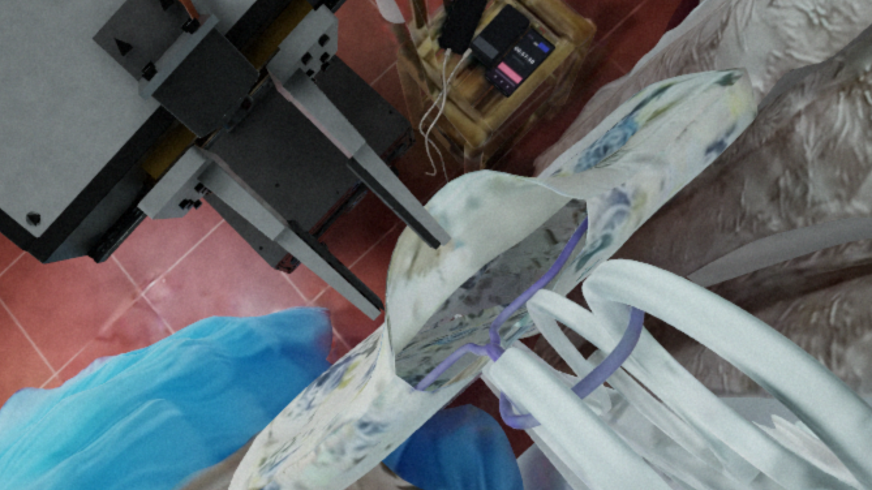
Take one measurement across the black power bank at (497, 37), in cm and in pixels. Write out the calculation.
Physical span ≈ 13.9 cm
Edges: (478, 58), (520, 13)
Span in pixels = sqrt((520 - 478)^2 + (58 - 13)^2) = 62 px
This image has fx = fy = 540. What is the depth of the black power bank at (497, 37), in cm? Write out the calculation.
Depth = focal length * physical span / span in pixels = 540 * 13.9 / 62 = 121.1 cm
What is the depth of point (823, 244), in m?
0.728
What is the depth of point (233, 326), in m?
0.764
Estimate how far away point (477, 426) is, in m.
1.023
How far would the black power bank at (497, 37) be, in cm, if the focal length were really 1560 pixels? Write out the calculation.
Depth = focal length * physical span / span in pixels = 1560 * 13.9 / 62 = 349.7 cm
